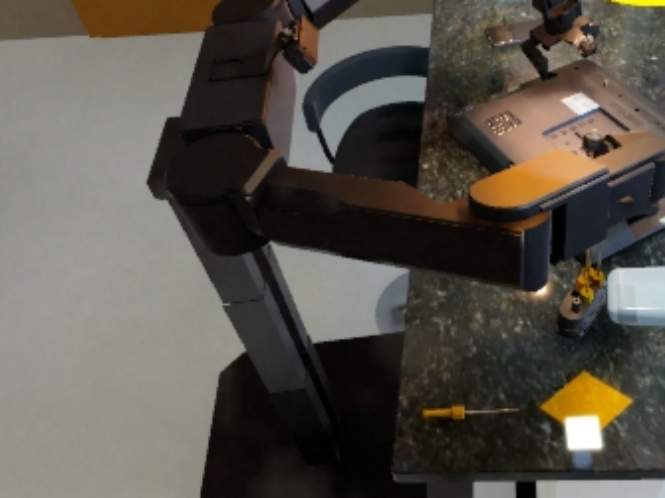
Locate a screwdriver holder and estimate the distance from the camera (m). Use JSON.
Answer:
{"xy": [568, 328], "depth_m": 0.919}

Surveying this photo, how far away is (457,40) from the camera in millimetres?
1514

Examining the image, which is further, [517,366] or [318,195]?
[517,366]

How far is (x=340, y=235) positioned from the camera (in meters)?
0.777

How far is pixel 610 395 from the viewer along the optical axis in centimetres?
85.8

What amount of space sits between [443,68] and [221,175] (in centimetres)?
77.3

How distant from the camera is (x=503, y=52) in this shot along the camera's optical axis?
1450 mm

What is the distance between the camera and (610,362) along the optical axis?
2.923 ft

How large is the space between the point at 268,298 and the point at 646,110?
77.8 centimetres

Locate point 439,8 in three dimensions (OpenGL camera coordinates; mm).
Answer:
(255, 582, -1623)

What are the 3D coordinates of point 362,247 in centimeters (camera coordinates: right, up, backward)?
(3.3, 0.2, -77.0)

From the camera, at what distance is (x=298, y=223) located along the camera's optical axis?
80.1cm

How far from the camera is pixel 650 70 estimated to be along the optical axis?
4.302 ft

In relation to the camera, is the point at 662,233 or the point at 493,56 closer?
the point at 662,233

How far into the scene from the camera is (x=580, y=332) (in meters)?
0.923

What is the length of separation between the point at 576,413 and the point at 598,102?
627mm

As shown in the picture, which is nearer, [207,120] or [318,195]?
[318,195]

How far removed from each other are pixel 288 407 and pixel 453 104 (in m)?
0.746
